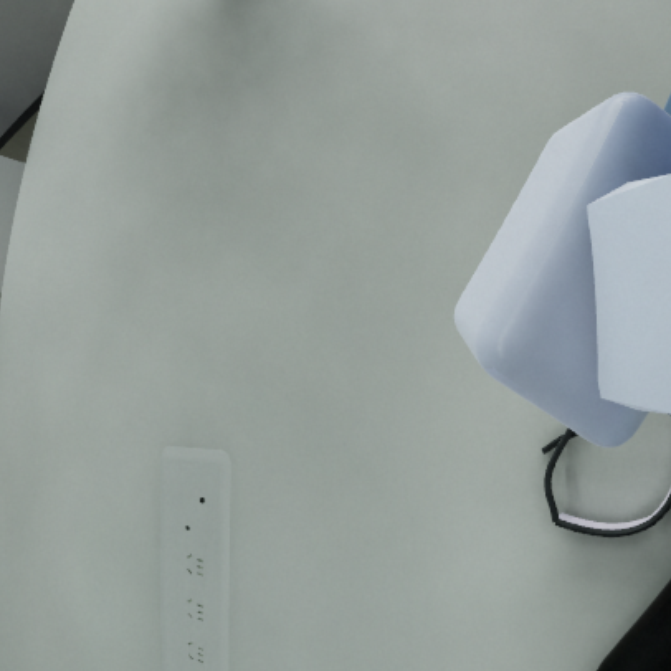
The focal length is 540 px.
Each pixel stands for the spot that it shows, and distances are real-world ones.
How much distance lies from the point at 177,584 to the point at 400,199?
1.236ft

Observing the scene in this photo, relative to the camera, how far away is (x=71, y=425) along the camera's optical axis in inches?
23.17

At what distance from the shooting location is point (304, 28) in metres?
0.449

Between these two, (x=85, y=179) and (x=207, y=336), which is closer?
(x=207, y=336)

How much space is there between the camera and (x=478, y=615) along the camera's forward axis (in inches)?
11.09

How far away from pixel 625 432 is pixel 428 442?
0.224 meters

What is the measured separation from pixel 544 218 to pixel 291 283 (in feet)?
1.031

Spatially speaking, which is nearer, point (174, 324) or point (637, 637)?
point (637, 637)

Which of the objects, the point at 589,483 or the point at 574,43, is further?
the point at 574,43

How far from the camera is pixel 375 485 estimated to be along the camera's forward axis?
33.9cm

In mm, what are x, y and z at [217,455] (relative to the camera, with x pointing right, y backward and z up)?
(-97, -428, -99)

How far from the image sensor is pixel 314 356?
0.385 meters

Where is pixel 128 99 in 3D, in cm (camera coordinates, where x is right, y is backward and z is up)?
(-26.9, -63.4, 32.1)

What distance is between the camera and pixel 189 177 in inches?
20.23

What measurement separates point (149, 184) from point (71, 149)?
0.280 meters

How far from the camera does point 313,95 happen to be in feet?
1.405

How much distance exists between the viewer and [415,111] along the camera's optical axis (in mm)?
365

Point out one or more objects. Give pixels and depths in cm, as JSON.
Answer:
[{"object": "safety glasses", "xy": [645, 524], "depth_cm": 22.0}]
